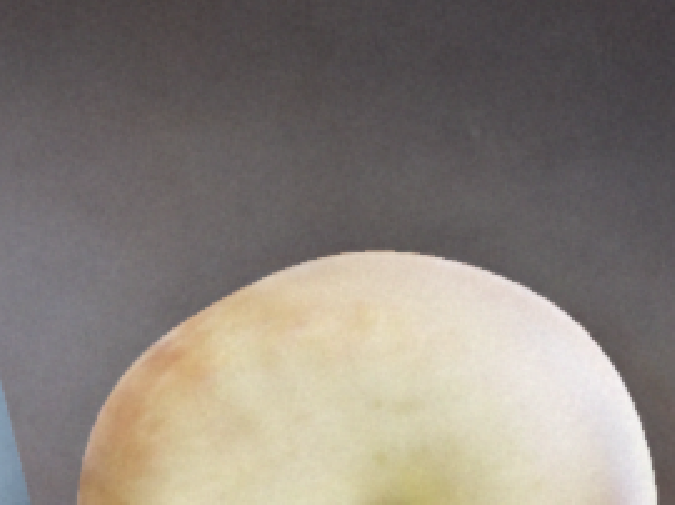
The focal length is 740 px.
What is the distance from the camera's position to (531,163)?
0.510ft

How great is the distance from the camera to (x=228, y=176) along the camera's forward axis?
0.158 m

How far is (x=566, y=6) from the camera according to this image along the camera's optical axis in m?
0.167

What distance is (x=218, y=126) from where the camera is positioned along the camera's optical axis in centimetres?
16.2

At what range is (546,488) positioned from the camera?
0.239 ft

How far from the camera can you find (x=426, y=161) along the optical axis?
15.7 centimetres

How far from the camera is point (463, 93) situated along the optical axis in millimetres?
161

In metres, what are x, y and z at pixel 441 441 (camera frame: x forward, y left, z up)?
(0.076, -0.011, -0.020)

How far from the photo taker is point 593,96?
160mm

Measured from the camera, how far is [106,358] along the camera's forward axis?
14.6 centimetres

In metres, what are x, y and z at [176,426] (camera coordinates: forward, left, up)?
(0.080, 0.018, -0.019)

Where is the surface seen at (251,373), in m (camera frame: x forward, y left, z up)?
(0.082, 0.009, -0.014)

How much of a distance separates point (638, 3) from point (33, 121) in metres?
0.129

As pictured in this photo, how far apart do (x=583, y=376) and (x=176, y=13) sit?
4.95 inches
